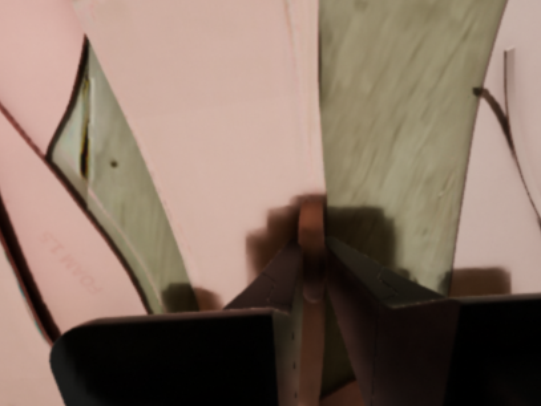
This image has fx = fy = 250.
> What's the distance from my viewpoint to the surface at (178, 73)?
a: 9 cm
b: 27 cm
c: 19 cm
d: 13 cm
a
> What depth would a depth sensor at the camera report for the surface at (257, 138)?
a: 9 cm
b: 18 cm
a
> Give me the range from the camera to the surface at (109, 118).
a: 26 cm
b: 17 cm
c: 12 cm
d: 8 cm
c
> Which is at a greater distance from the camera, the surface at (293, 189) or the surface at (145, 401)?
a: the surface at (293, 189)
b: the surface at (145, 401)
a
